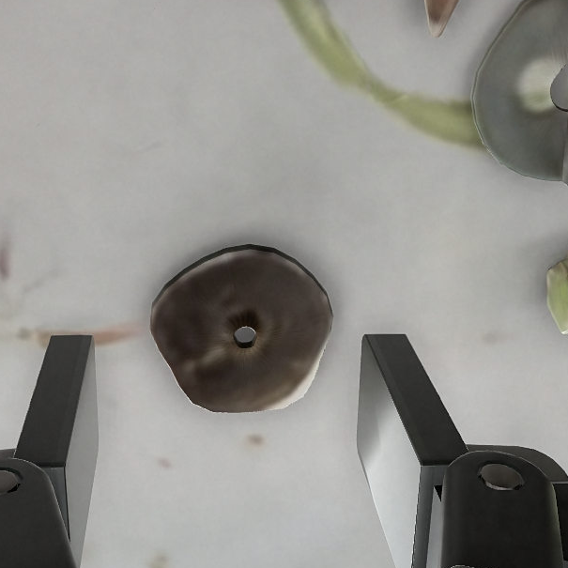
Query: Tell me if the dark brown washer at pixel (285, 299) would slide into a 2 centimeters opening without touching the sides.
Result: no
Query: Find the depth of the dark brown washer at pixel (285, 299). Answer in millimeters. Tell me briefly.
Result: The dark brown washer at pixel (285, 299) is at a depth of 167 millimeters.
